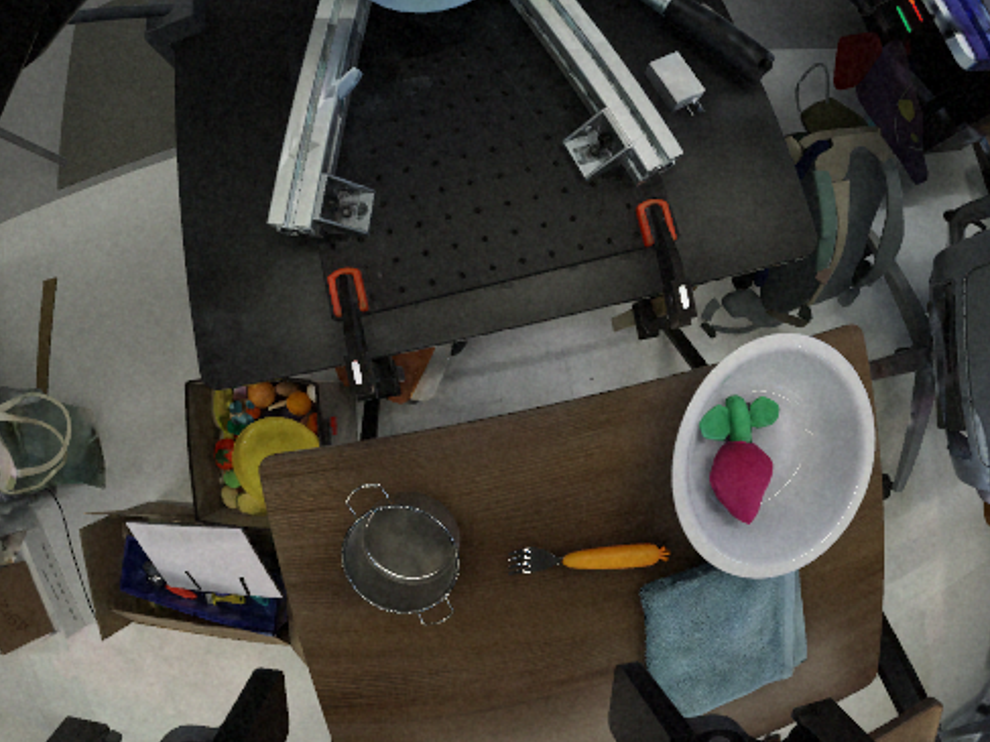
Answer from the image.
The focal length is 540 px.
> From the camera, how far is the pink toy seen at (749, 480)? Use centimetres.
Somewhere near 39.0 cm.
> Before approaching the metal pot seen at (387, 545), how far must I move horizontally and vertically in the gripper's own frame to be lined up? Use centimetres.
Shift 4.3 cm left and 8.3 cm down.
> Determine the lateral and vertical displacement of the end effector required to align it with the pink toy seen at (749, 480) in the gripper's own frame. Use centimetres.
You'd move 26.8 cm right and 2.0 cm down.
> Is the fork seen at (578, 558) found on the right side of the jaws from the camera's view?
yes
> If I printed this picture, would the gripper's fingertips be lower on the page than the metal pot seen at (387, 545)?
Yes.
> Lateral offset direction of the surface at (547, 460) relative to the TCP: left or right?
Should be right.
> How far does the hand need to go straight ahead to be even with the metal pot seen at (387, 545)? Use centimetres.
35.2 cm.
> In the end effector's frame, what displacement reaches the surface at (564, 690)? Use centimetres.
Move 12.7 cm right, 24.2 cm down and 33.2 cm forward.
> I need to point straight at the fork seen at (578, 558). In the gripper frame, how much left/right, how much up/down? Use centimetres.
Shift 12.7 cm right and 8.9 cm down.
